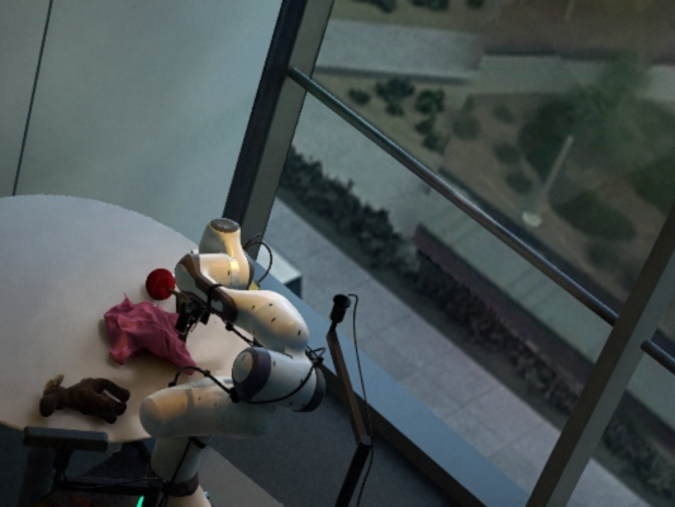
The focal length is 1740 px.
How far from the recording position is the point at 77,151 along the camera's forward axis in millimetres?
5222

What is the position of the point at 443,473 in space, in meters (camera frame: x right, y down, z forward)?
(0.356, 0.736, 5.830)

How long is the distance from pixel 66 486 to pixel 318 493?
6.936 feet

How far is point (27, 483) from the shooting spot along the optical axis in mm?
4750

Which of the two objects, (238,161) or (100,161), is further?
(238,161)

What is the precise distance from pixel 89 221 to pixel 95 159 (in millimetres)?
665

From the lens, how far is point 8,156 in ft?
16.366

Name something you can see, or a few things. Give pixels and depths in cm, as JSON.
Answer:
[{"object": "brown plush toy", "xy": [76, 397], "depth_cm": 409.0}, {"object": "pink cloth", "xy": [126, 322], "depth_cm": 429.2}]

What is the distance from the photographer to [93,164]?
532.0 centimetres

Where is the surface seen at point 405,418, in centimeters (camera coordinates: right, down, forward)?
(23.4, 56.7, 596.8)

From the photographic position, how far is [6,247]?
4.511 m

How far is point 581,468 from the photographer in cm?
561.1

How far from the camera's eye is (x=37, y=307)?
14.326 feet

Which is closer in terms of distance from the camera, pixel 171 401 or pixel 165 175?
pixel 171 401

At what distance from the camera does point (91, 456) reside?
5.538 meters

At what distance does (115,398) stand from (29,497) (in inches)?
28.86

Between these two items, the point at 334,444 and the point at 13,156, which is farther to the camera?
the point at 334,444

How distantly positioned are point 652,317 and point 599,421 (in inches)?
17.26
